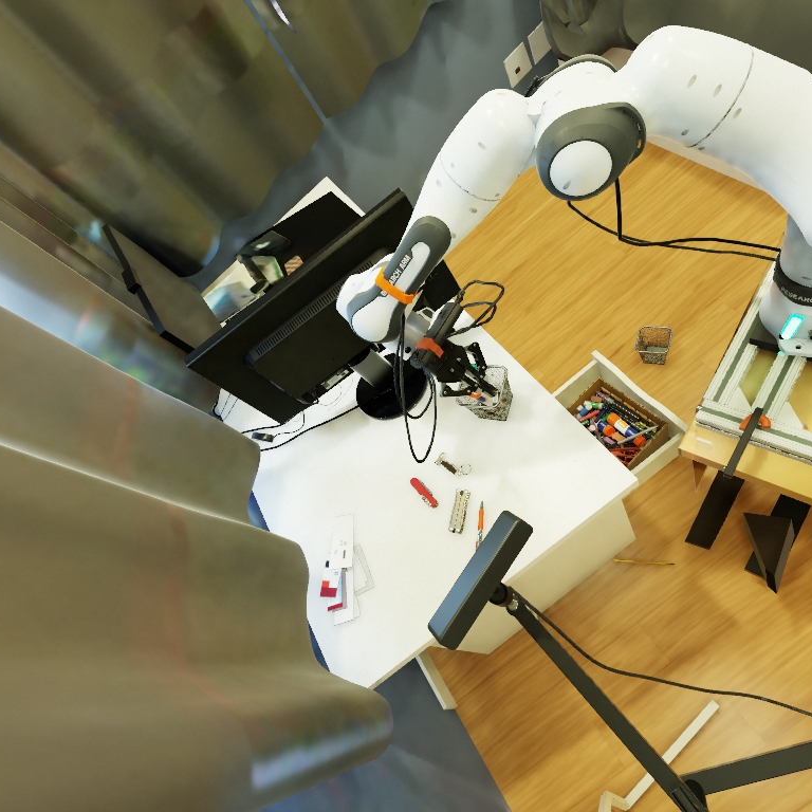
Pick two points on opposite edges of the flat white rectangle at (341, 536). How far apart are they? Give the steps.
True size: about 12.7 cm
Edge pixels: (340, 568), (343, 515)
Size in the image = sqrt((343 - 340)^2 + (568 - 515)^2) = 53 px
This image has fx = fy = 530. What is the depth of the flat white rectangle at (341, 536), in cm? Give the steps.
Distance from the camera = focal length * true size / size in the image = 530 * 12.7 / 53 = 127.0 cm
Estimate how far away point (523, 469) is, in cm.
112.7
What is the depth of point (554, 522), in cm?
105.4
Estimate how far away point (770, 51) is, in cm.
152.2
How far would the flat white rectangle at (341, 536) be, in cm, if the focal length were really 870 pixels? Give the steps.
Distance from the camera = focal length * true size / size in the image = 870 * 12.7 / 53 = 208.5 cm
